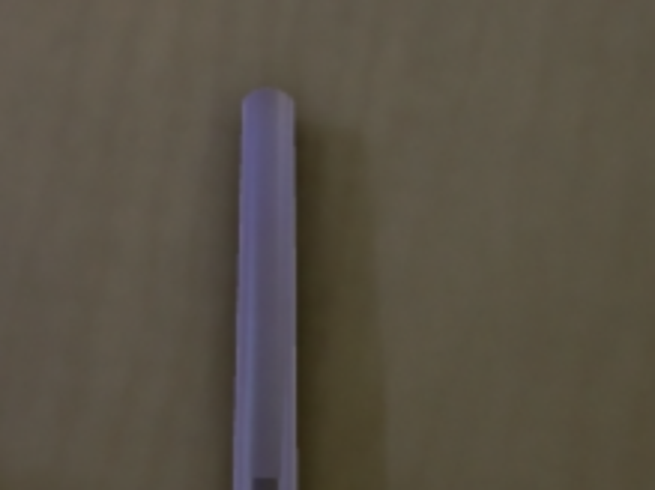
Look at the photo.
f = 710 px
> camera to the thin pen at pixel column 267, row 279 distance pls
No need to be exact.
0.12 metres
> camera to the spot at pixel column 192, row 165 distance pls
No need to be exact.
0.14 metres
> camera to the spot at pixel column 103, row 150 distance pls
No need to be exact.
0.14 metres
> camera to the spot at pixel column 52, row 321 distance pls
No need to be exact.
0.13 metres
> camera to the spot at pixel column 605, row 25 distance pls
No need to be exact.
0.16 metres
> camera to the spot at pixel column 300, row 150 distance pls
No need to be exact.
0.14 metres
